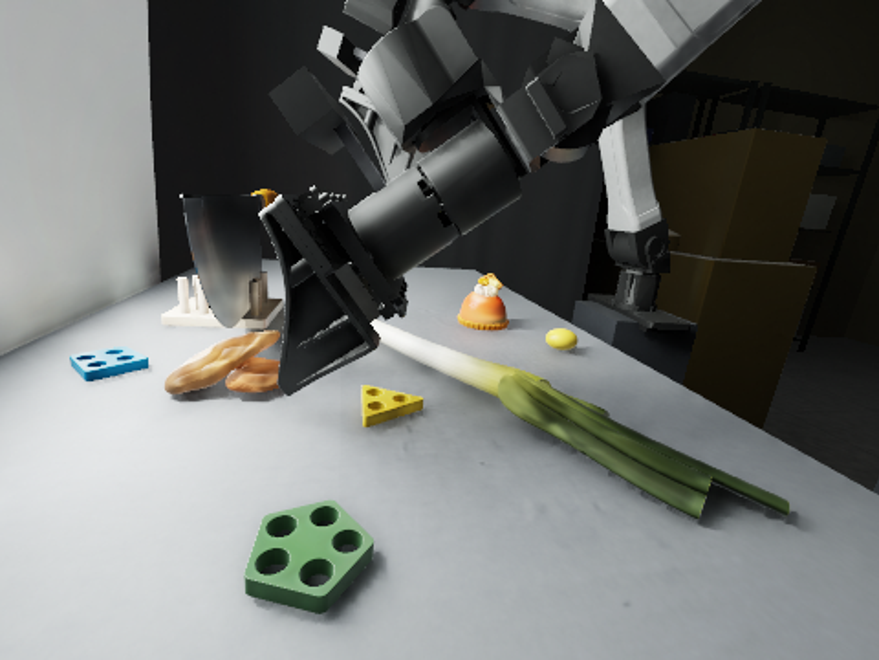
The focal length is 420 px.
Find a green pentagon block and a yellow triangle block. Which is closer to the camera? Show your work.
Green pentagon block: pixel (317, 549), depth: about 17.1 cm
Yellow triangle block: pixel (376, 400), depth: about 30.1 cm
Compare the depths: 17.1 < 30.1
Closer: green pentagon block
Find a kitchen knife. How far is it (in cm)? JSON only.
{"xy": [215, 222], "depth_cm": 34.4}
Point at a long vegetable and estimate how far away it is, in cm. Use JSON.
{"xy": [663, 479], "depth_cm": 23.2}
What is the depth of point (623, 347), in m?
0.658
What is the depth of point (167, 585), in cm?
15.9
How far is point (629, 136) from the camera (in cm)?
59.0
